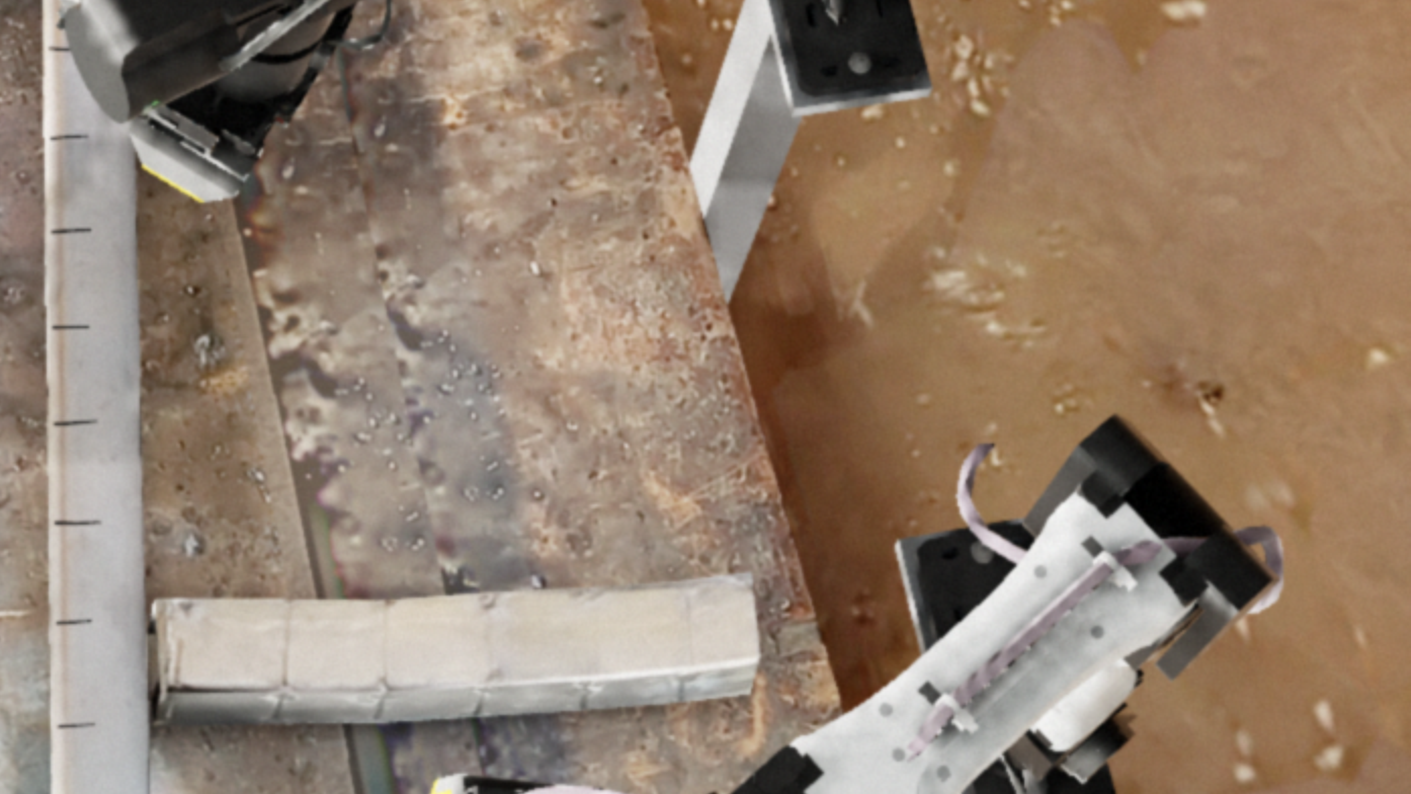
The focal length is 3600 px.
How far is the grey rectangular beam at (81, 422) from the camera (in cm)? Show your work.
Real size ≈ 4.7 cm
Endpoints: (48, 423), (141, 421)
Size in the image = sqrt((141 - 48)^2 + (423 - 421)^2) = 93 px
Distance from the camera = focal length * real size / size in the image = 3600 * 4.7 / 93 = 181.9 cm
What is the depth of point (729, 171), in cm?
230.3
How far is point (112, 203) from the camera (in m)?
1.88
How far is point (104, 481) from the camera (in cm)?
182.2
